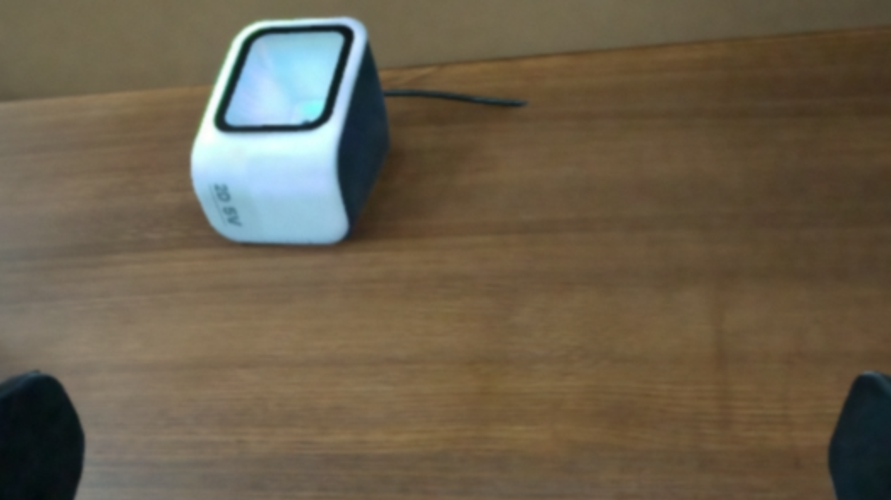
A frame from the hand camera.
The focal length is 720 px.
will need to grip the white barcode scanner seen at 313,183, how wide is it
Tell me briefly.
The white barcode scanner seen at 313,183: about 11.2 centimetres.
